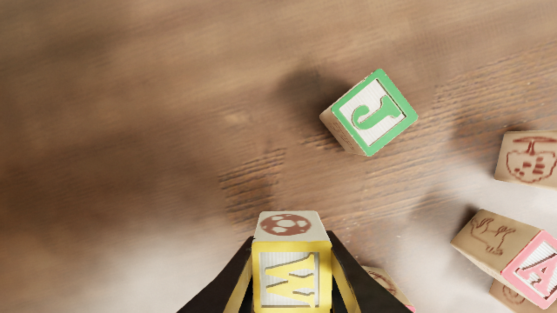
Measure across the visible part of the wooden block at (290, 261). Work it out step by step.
Physical span ≈ 2.9 cm
Edge pixels: (251, 261), (330, 261)
Span in pixels = 330 - 251 = 79 px
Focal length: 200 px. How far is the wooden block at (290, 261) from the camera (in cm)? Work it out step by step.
Distance from the camera = focal length · physical span / span in pixels = 200 · 2.9 / 79 = 7.3 cm
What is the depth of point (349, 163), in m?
0.125
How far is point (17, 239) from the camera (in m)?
0.133
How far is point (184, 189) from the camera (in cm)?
12.8
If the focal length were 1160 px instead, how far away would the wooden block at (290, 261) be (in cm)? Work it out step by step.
Distance from the camera = focal length · physical span / span in pixels = 1160 · 2.9 / 79 = 42.6 cm
